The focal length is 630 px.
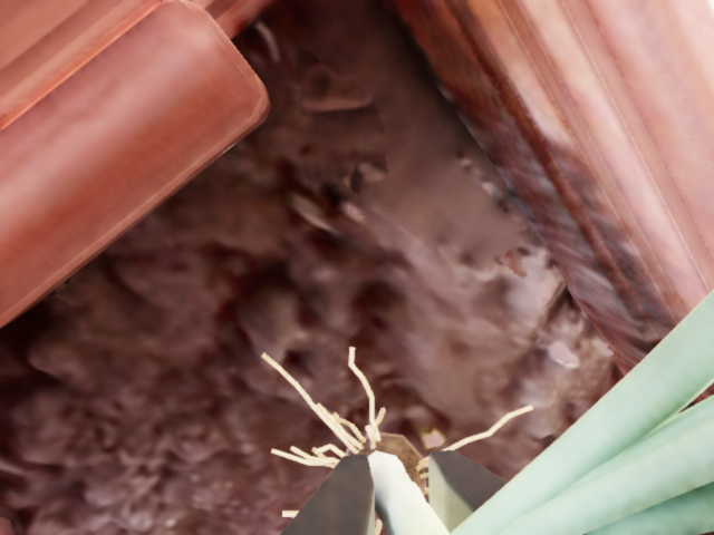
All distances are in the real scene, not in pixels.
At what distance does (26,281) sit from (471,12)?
9.1 centimetres

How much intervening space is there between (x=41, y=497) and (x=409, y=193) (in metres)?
0.119

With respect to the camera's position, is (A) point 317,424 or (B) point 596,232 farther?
(A) point 317,424

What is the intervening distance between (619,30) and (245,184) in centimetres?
8.6

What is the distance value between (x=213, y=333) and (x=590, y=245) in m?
0.093

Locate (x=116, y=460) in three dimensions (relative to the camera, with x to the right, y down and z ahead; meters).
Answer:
(-0.061, 0.049, 0.160)

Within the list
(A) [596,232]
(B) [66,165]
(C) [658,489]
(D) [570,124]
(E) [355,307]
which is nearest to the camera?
(C) [658,489]

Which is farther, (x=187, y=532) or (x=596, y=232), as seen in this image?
(x=187, y=532)

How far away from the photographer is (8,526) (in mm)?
156

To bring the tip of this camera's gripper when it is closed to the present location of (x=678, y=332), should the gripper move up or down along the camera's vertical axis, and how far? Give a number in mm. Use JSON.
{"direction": "up", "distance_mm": 32}

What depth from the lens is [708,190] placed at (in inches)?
4.14

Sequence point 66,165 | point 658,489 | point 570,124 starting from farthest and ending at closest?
point 570,124 > point 66,165 > point 658,489

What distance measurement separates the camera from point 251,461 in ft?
0.545

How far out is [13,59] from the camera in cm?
8.1

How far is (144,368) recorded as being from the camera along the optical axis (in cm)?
15.6

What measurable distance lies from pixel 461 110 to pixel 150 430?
0.366 feet

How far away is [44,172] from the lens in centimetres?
9.1

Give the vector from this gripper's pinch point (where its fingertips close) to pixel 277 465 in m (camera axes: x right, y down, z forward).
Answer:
(-0.028, 0.016, 0.062)

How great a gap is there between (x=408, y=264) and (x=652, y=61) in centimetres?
8.1

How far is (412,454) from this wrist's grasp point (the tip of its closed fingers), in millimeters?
28

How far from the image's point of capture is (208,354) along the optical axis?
6.31 inches

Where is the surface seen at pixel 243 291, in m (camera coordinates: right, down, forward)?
(-0.029, 0.006, 0.159)

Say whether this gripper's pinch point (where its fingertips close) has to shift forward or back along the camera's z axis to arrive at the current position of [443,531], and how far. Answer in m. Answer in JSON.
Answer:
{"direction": "back", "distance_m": 0.038}

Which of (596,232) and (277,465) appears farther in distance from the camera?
(277,465)

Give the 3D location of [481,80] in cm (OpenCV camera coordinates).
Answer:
(2.6, -3.9, 13.1)

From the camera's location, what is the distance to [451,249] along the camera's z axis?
0.164 m

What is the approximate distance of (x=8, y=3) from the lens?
0.070m
